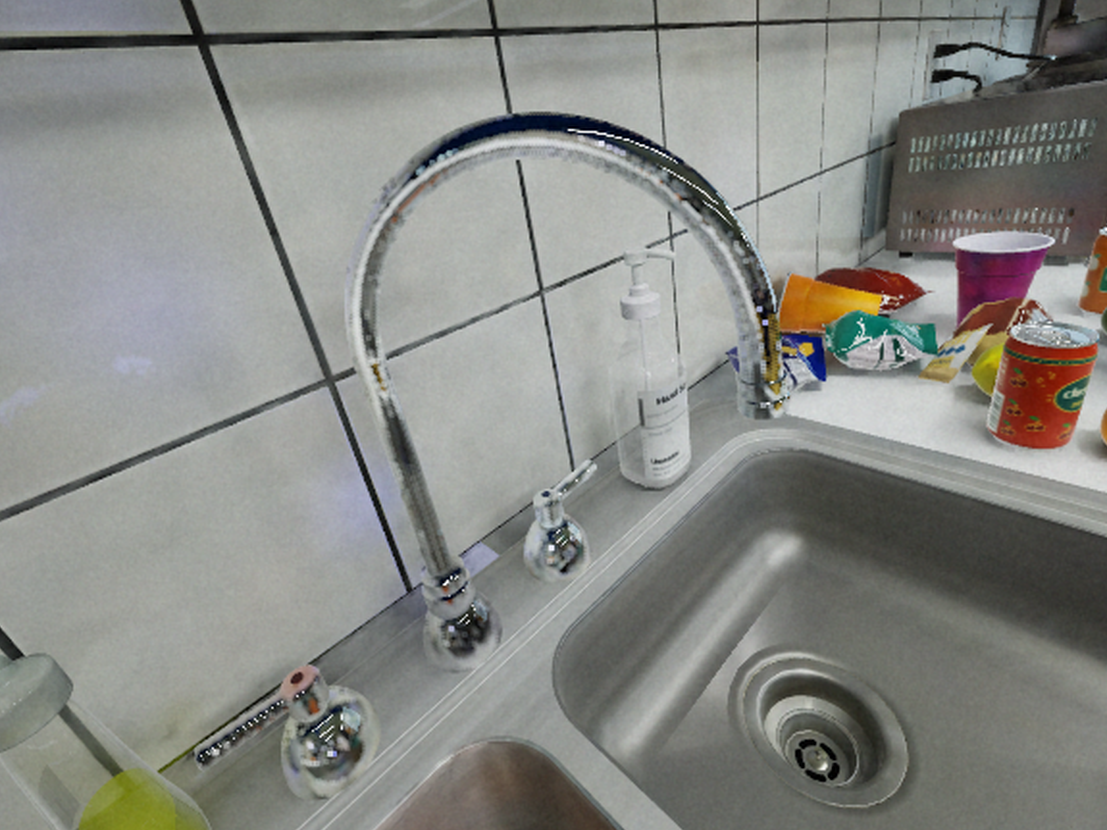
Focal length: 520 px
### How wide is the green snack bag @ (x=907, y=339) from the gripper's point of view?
64 millimetres

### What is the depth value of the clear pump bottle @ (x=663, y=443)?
474 millimetres

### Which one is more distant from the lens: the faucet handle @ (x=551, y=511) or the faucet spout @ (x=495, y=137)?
the faucet handle

